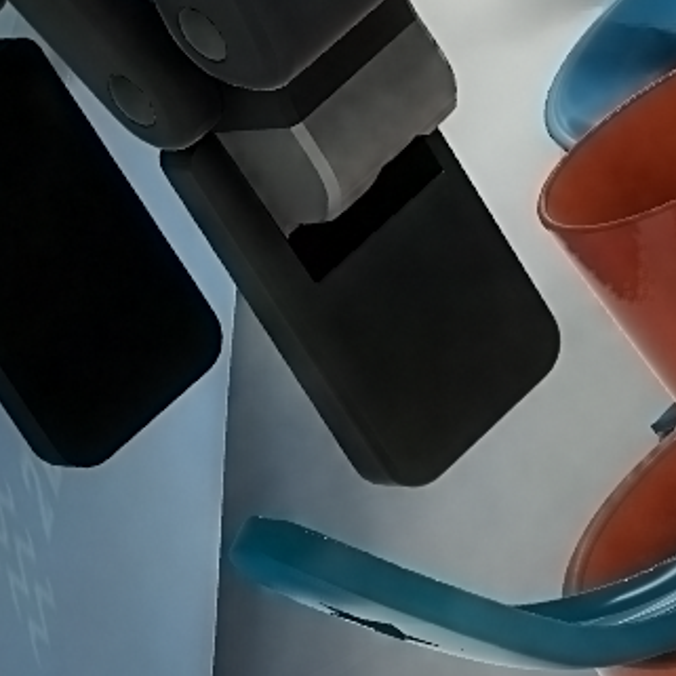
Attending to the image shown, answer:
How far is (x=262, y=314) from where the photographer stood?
429 mm

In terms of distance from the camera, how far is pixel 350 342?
427 mm

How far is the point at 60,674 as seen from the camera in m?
0.560

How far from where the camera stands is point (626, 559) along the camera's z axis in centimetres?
51.1

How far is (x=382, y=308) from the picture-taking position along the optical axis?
1.407 feet

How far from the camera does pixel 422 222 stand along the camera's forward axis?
43.1cm

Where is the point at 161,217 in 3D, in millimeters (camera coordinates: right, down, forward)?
(-25, -17, 719)

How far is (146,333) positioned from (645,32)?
285 millimetres

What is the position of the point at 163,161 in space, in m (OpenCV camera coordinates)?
(-0.015, -0.015, 0.423)

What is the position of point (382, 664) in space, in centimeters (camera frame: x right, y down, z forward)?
(0.6, 4.1, 62.8)

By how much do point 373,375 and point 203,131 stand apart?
29 mm

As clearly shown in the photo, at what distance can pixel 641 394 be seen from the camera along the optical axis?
0.657 meters

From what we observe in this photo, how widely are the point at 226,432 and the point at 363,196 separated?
0.294m

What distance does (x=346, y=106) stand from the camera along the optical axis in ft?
1.351

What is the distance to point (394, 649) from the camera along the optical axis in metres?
0.629
